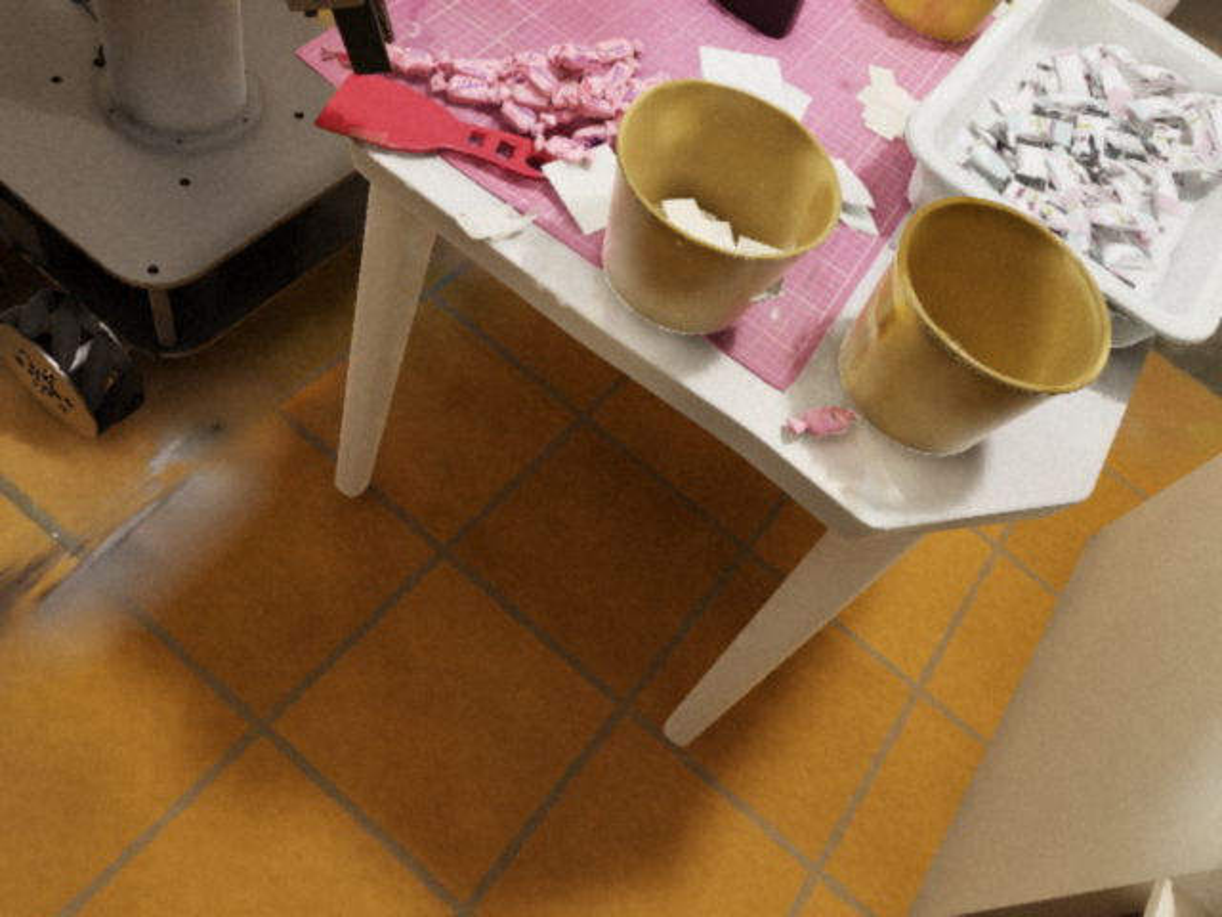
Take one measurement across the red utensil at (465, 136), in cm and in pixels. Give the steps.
True size: about 17.2 cm
Edge pixels: (332, 97), (551, 162)
Apparent size = sqrt((551 - 332)^2 + (162 - 97)^2) = 228 px
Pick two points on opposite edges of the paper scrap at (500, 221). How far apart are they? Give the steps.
True size: about 5.4 cm
Edge pixels: (456, 221), (528, 221)
Apparent size = 528 - 456 = 72 px
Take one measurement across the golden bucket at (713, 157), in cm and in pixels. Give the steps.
True size: about 17.6 cm
Edge pixels: (611, 288), (786, 112)
Apparent size = sqrt((786 - 611)^2 + (288 - 112)^2) = 248 px
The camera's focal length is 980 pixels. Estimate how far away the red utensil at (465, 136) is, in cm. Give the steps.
Depth = focal length * true size / apparent size = 980 * 17.2 / 228 = 73.9 cm
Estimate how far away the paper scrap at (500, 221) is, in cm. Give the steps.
Depth = focal length * true size / apparent size = 980 * 5.4 / 72 = 73.5 cm
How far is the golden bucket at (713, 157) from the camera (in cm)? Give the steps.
Depth = focal length * true size / apparent size = 980 * 17.6 / 248 = 69.5 cm
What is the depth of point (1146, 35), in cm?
99.3
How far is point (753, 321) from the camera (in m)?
0.745
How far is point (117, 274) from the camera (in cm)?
110.7
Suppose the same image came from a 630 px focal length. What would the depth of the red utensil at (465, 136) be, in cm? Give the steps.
Depth = focal length * true size / apparent size = 630 * 17.2 / 228 = 47.5 cm
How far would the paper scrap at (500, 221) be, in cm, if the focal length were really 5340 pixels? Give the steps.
Depth = focal length * true size / apparent size = 5340 * 5.4 / 72 = 400.5 cm
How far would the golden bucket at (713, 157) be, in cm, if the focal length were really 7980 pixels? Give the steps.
Depth = focal length * true size / apparent size = 7980 * 17.6 / 248 = 566.3 cm
